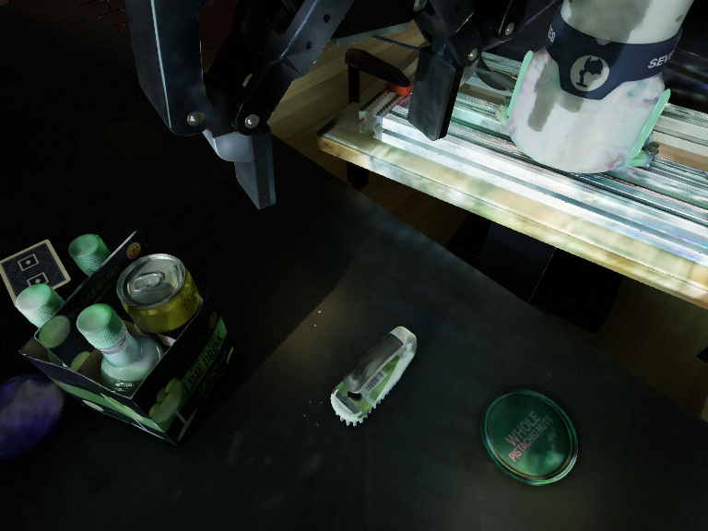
**Question:** If I drew a straight line from the white scrub brush at pixel 377,369 to the can at pixel 160,289, how long would it be, in cm? Return JSON.
**Answer:** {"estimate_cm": 19.4}

**Question:** So how much further back is the point at 254,229 than the green round lid at pixel 534,421, then, in cm? Return JSON.
**Answer:** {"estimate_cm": 16.8}

**Question:** Find the distance between the can at pixel 160,289 and the camera. In cm, please. Return JSON.
**Answer:** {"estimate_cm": 36.8}

